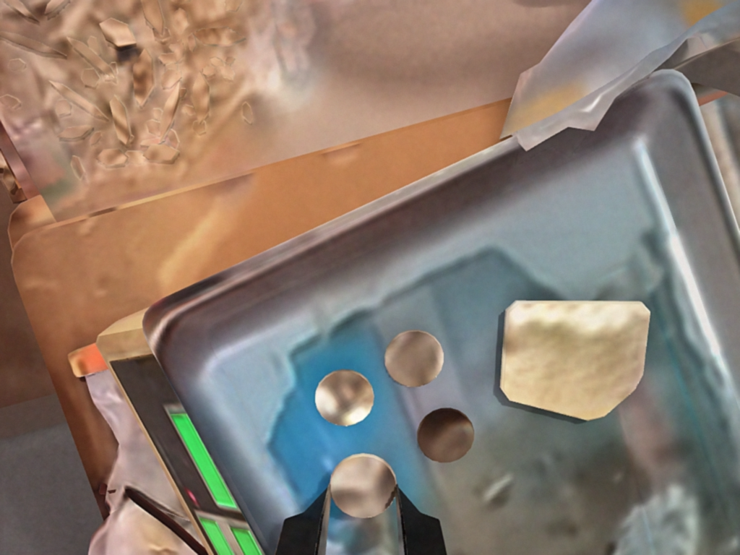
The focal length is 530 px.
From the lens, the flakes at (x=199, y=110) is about 0.345 meters away.
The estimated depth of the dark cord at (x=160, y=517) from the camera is 0.355 meters.
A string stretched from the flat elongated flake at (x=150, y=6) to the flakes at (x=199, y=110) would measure 0.070 meters.
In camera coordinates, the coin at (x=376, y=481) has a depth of 0.194 meters.
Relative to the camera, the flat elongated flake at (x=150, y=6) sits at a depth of 0.336 meters.
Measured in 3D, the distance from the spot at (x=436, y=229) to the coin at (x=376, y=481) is 0.100 meters.
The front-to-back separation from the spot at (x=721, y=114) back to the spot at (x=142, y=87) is 0.130 meters.
